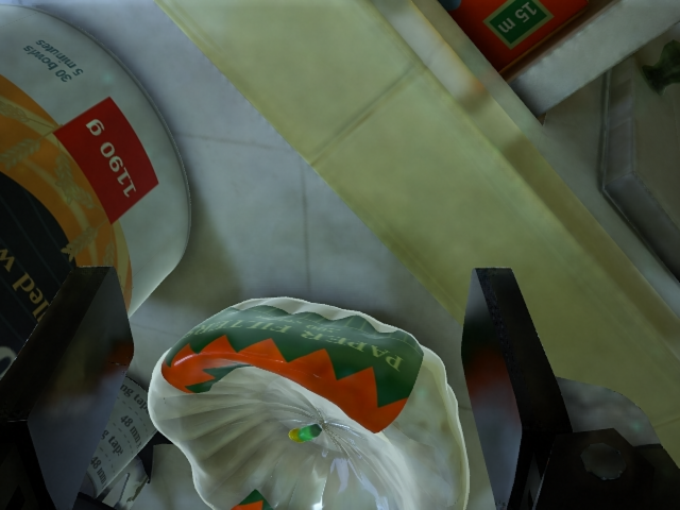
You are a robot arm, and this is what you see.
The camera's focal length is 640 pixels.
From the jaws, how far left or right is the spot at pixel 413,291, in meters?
right by 0.036 m
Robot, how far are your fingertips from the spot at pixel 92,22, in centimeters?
15.7 cm
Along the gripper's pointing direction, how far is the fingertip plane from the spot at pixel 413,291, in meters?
0.095 m
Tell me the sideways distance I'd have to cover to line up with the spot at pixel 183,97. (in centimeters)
left by 4.8 cm
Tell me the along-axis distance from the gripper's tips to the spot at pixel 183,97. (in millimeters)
124 mm
